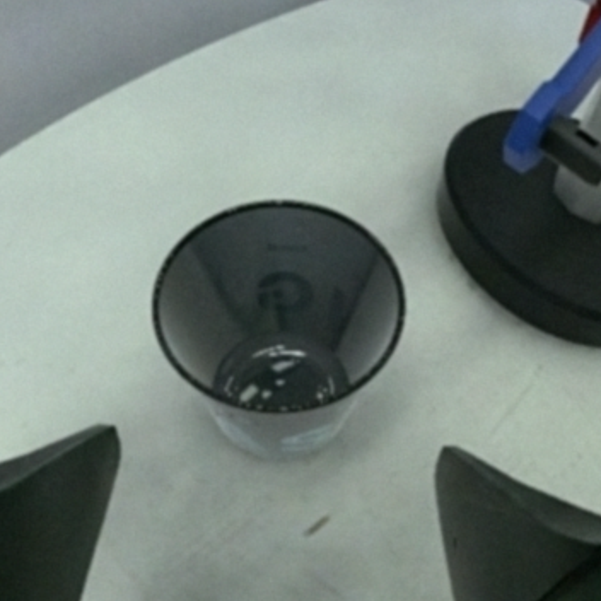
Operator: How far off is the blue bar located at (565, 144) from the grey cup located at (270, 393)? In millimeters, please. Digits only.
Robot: 179
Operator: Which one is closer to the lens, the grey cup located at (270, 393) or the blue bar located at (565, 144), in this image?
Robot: blue bar
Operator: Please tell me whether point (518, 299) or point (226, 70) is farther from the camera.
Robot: point (226, 70)
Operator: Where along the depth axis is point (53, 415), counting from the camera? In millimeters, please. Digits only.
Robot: 253
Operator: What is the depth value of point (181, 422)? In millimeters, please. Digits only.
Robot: 254
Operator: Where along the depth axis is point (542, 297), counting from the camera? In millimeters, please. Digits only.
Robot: 265
